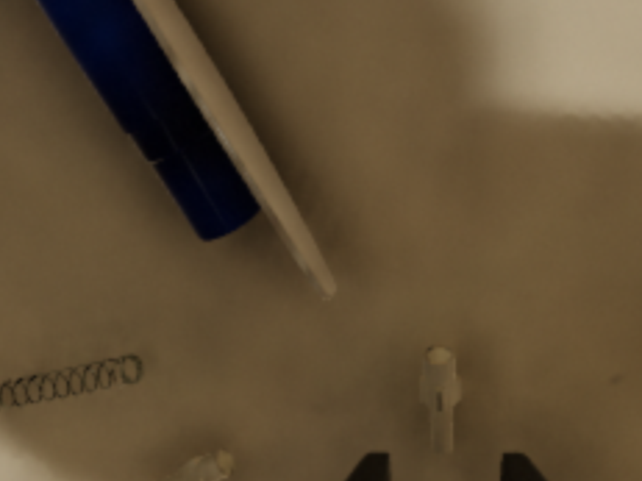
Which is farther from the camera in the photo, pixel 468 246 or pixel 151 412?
pixel 151 412

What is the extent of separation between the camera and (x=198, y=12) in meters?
0.103

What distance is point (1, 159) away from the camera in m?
0.121

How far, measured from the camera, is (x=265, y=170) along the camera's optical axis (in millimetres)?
105

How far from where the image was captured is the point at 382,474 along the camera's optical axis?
3.96 inches

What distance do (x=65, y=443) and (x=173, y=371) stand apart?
2.8 centimetres

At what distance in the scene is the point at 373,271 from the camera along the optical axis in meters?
0.114

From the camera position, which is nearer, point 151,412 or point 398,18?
point 398,18

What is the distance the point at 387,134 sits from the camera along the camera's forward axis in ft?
0.341

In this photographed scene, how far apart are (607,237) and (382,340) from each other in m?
0.035

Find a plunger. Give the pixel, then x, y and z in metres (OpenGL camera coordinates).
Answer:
(218, 465), at (-0.015, -0.035, -0.133)

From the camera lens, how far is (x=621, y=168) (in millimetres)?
98

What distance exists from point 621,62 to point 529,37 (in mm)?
11

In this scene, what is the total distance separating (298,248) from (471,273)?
2.3cm

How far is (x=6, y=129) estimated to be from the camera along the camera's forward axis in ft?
0.388

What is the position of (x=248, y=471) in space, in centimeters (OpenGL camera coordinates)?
(-1.1, -3.7, -13.8)

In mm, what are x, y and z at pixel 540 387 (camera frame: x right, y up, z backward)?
(31, -21, -116)
